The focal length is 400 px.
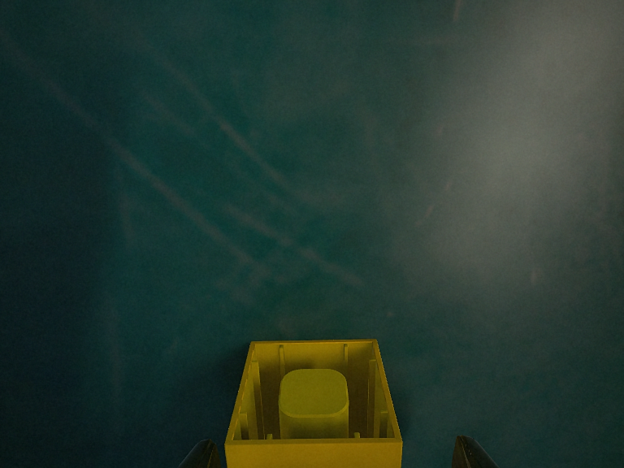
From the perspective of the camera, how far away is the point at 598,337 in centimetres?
10.0

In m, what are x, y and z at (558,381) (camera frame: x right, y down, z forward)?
(0.065, 0.039, 0.104)

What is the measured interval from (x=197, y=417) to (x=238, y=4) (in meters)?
0.101

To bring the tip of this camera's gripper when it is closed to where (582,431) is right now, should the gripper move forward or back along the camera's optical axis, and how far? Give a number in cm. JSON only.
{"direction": "forward", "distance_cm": 1.9}

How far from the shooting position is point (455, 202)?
0.088 metres

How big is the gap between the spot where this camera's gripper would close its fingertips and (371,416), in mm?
14

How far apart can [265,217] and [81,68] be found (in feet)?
0.155

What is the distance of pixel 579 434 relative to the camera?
0.110 metres

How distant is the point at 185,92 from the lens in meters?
0.081

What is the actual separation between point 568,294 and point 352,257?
0.053 m

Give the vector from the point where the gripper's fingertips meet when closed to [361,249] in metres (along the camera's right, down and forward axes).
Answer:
(0.007, -0.049, 0.001)

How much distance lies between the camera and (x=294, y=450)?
71 mm

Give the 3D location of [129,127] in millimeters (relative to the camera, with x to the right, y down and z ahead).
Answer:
(-38, -22, 84)

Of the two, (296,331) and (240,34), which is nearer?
(240,34)

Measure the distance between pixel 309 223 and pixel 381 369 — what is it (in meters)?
0.036

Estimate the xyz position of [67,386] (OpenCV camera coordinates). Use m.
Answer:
(-0.065, 0.040, 0.106)

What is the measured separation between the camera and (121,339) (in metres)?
0.101

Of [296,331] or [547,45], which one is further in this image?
[296,331]

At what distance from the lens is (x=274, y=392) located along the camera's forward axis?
0.342 feet

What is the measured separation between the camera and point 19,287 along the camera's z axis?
96mm

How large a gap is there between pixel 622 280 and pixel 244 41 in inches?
3.98

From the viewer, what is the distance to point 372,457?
72 mm

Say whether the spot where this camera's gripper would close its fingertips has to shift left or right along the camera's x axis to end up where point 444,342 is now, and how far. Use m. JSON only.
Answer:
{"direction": "right", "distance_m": 0.029}
